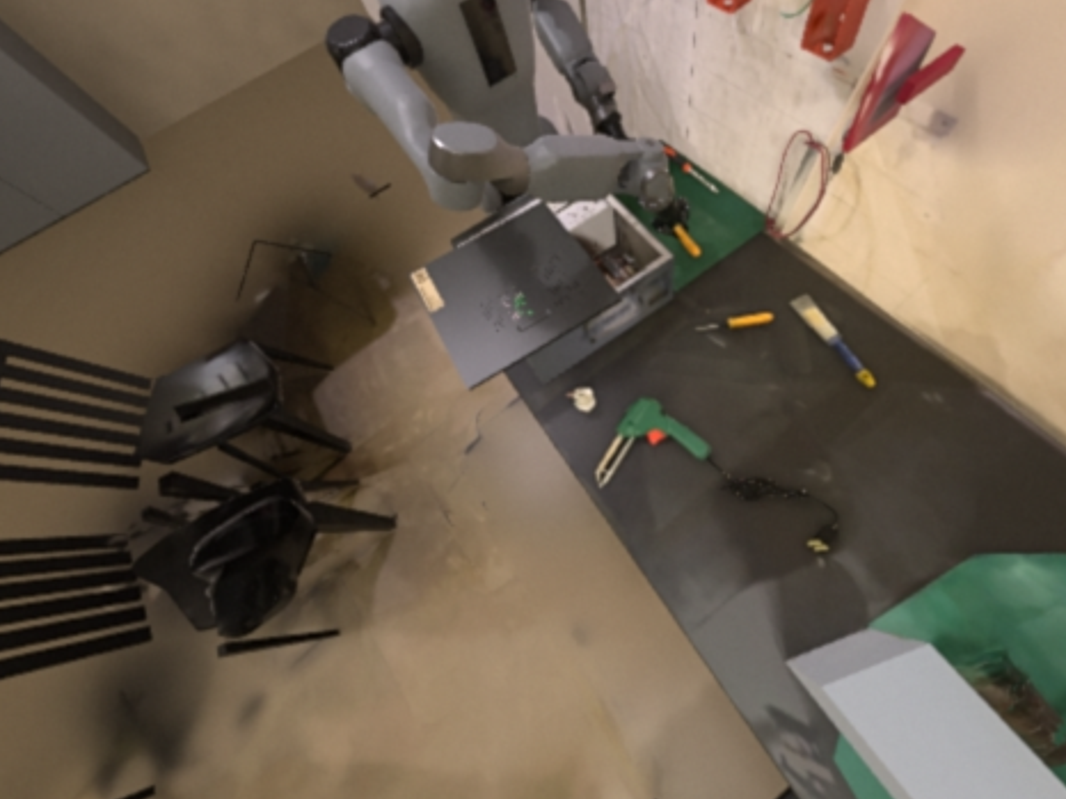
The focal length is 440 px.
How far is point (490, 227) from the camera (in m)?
1.029
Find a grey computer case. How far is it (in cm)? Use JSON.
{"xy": [650, 287], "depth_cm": 95.8}
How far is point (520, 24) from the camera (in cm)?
85.7
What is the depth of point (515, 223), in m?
1.019
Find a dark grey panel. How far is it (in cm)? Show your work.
Location: (449, 303)
Edges: (437, 333), (582, 248)
Apparent span = √((582 - 437)² + (333 - 248)²) = 168 px
Actual span ≈ 36.4 cm
Depth = focal length · actual span / apparent span = 440 · 36.4 / 168 = 95.3 cm
